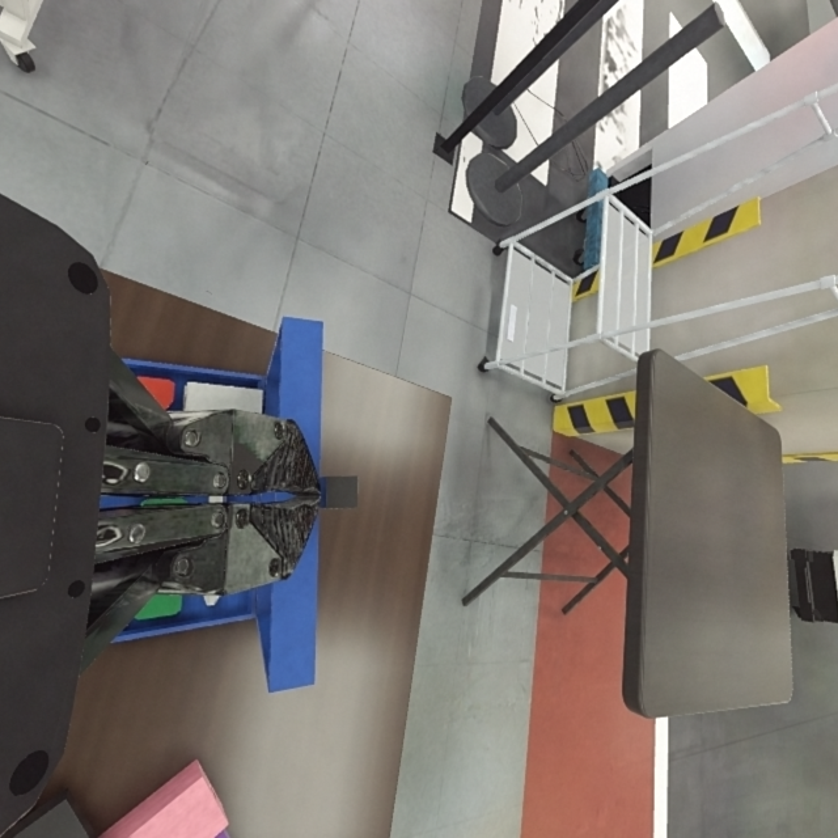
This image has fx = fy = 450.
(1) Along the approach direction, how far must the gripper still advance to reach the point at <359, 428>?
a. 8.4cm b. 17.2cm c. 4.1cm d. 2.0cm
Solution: b. 17.2cm
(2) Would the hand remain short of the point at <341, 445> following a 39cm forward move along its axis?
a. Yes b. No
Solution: b. No
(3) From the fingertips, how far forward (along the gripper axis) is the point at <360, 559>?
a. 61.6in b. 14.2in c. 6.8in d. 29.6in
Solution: c. 6.8in
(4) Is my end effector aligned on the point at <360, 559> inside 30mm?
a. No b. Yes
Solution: a. No
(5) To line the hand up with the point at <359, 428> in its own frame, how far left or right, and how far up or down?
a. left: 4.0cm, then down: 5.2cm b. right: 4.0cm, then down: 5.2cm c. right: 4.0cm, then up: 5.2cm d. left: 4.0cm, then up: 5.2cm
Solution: d. left: 4.0cm, then up: 5.2cm
